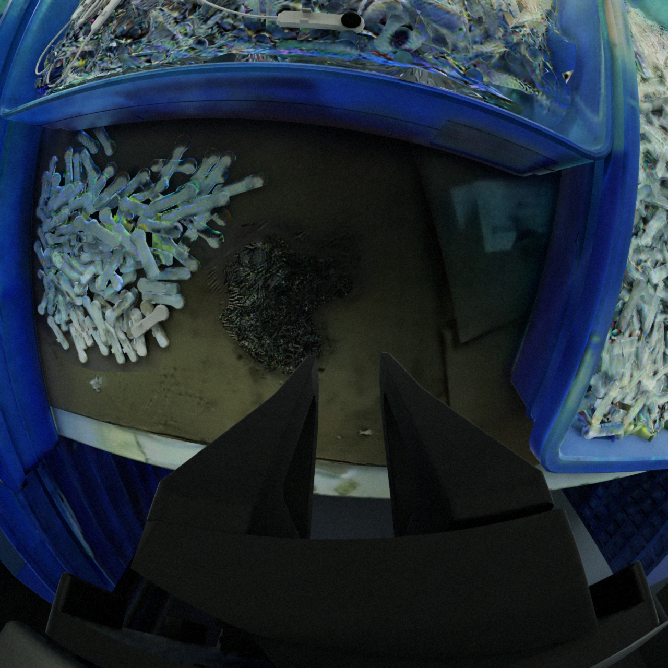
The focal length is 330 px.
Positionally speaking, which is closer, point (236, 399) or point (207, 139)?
point (207, 139)

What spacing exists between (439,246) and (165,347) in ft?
0.72

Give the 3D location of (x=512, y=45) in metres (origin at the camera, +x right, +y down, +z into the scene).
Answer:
(0.096, -0.155, 0.107)

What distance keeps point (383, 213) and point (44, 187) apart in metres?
0.31

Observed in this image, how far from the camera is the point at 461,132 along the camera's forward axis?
0.14m

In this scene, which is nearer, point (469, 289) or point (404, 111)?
point (404, 111)

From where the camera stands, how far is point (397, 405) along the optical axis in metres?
0.08

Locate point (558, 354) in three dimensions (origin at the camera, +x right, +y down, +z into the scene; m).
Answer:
(0.131, 0.012, 0.159)

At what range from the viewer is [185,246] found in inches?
8.31

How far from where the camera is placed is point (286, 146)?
190 millimetres

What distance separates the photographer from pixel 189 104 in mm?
148

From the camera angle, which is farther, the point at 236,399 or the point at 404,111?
the point at 236,399

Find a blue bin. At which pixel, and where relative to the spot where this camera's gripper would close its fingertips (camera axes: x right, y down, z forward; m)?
(592,195), offset (0.145, -0.093, 0.017)

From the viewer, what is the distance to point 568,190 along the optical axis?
16.5 centimetres

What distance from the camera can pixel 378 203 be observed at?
198mm

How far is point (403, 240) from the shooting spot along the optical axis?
0.20m

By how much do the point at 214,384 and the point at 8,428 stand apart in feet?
0.82

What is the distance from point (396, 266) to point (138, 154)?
21.5 centimetres
